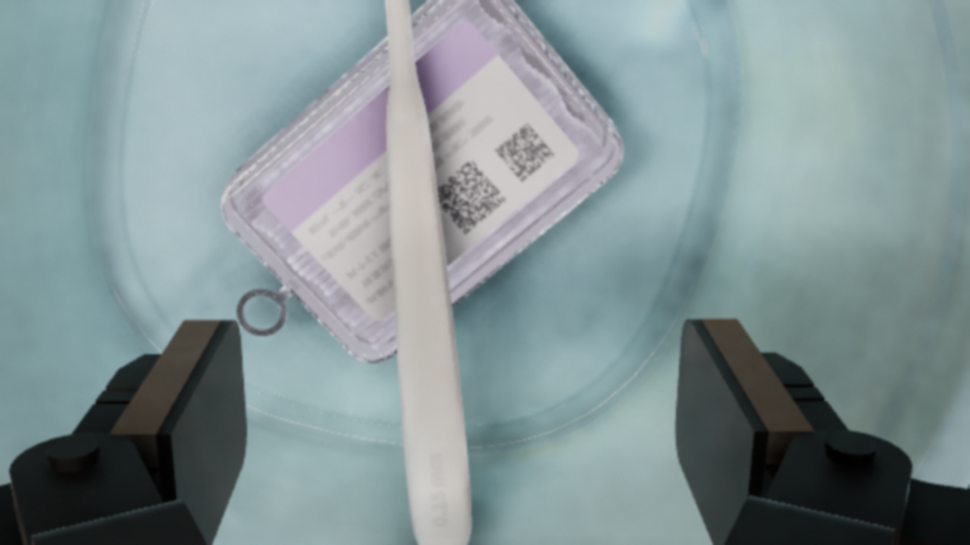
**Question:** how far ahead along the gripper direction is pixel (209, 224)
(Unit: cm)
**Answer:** 13.6 centimetres in the pointing direction.

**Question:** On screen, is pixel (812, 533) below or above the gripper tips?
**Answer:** In the image, pixel (812, 533) is below the gripper tips.

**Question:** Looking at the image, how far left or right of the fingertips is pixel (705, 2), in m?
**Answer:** 0.062 metres right, roughly.

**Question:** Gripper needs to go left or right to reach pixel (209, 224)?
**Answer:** Going by the photo, left.

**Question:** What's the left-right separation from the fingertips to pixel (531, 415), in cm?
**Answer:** Close to 2.0 centimetres right.

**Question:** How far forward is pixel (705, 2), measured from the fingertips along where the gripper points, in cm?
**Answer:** Still 14.0 centimetres.

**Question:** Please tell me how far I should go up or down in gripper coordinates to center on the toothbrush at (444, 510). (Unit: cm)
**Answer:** It's 7.8 centimetres down in the gripper's frame.

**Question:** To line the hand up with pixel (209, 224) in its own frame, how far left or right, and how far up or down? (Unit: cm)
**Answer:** Move the gripper 6.5 centimetres left and 1.6 centimetres down.

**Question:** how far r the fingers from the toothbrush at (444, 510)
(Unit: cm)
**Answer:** It measures 12.4 centimetres.

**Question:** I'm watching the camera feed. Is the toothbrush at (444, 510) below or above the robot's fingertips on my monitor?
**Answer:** In the photo, the toothbrush at (444, 510) is below the robot's fingertips.

